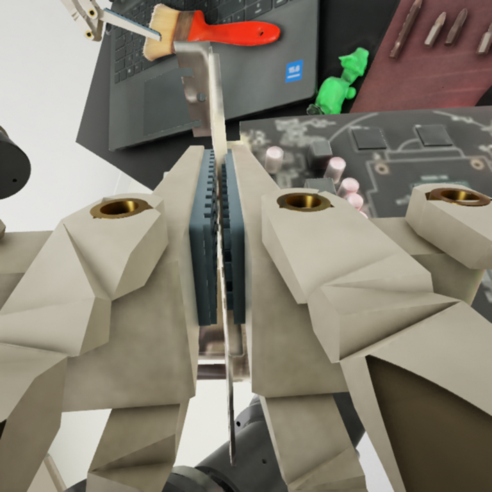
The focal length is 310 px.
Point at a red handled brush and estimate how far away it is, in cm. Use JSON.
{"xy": [170, 30], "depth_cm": 40.8}
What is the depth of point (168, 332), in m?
0.04
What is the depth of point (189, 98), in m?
0.12
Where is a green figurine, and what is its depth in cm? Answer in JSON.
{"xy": [332, 91], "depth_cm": 29.0}
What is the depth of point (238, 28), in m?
0.35
